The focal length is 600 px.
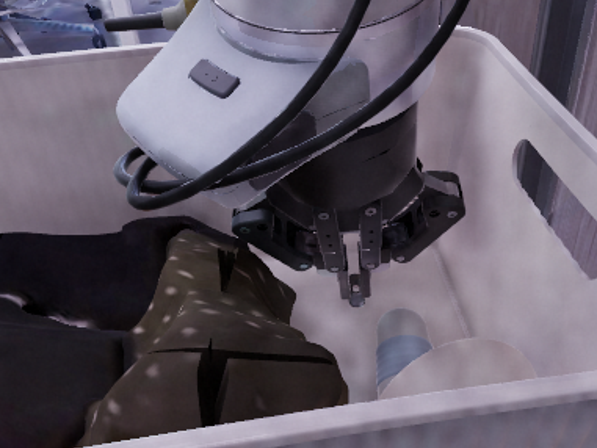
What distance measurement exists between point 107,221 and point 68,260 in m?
0.073

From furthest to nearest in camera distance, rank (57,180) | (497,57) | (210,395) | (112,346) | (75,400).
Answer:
(57,180), (497,57), (112,346), (75,400), (210,395)

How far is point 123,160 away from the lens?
0.871 feet

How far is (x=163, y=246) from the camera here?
1.272 feet

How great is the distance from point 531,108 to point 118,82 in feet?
0.821

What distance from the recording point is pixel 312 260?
35.9 cm

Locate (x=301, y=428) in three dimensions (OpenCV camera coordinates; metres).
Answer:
(0.001, 0.051, 0.149)

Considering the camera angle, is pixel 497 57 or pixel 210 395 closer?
pixel 210 395

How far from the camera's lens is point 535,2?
1.764 m

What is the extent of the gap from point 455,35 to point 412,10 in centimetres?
20.0

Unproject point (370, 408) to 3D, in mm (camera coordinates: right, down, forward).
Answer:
(19, 47, 153)

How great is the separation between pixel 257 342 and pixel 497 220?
0.175 metres

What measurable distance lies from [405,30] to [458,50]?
203mm

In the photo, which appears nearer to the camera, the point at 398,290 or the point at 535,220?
the point at 535,220

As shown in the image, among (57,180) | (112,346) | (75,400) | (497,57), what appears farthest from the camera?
(57,180)

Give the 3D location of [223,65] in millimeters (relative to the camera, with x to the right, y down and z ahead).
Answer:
(-26, -57, 218)

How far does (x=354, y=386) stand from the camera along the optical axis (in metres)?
0.369

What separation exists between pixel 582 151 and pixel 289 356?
0.162 metres

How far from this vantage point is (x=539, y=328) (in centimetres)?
30.4

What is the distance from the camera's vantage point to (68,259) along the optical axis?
1.243 ft

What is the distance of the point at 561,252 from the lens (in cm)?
28.4

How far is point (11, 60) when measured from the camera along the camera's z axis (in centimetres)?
37.8
